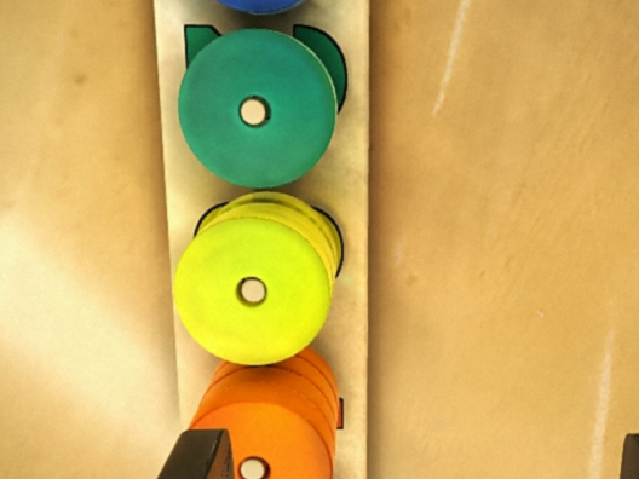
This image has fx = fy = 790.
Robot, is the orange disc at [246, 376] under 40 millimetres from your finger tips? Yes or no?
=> no
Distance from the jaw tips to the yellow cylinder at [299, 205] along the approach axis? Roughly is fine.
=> 8 centimetres
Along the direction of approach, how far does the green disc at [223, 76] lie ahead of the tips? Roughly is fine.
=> 7 centimetres
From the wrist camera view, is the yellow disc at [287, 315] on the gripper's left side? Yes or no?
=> yes
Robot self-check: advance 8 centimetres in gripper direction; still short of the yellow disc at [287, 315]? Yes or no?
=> no
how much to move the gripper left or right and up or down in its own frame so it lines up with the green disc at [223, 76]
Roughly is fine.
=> 4 centimetres to the left, then 6 centimetres up
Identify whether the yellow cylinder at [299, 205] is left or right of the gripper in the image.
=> left
